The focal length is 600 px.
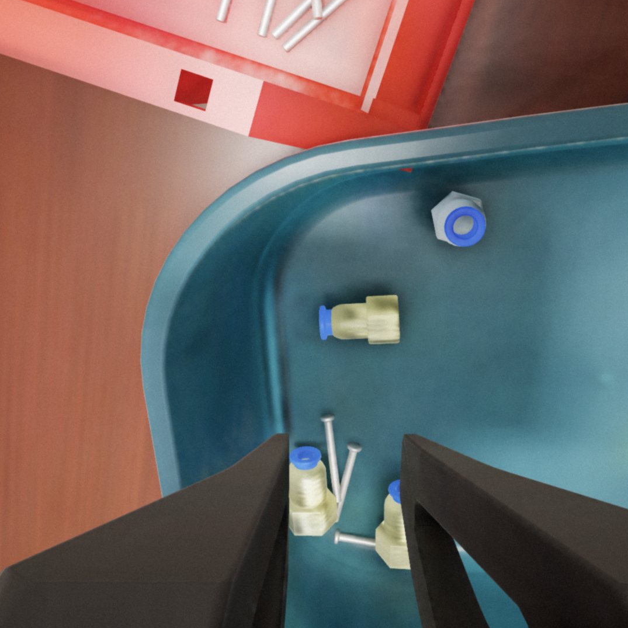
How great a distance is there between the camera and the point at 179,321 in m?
0.133

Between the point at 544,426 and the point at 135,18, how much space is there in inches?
7.00

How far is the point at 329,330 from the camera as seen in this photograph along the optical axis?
18.3 centimetres

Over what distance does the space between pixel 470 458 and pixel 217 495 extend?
0.140ft

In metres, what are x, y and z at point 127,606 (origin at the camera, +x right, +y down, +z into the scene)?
(-0.013, 0.021, 0.043)

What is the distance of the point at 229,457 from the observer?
16.9cm

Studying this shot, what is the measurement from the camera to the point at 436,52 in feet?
0.495

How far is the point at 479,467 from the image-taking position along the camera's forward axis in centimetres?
8.7

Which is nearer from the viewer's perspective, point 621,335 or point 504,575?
point 504,575

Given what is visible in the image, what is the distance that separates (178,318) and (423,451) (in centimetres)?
6.2

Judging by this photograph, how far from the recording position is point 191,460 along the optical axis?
0.147 meters

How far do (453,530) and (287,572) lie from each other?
0.036 m

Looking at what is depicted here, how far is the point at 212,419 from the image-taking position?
158 mm

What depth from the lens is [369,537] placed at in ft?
0.717

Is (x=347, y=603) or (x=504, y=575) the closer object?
(x=504, y=575)

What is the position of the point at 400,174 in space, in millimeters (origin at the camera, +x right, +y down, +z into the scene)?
(25, -41, 174)

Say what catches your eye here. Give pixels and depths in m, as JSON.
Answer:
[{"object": "beige connector", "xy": [362, 316], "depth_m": 0.180}, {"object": "thin metal fastener", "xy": [222, 7], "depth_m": 0.164}, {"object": "grey push fitting", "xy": [464, 211], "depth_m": 0.156}]

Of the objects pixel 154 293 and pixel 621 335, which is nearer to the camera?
pixel 154 293
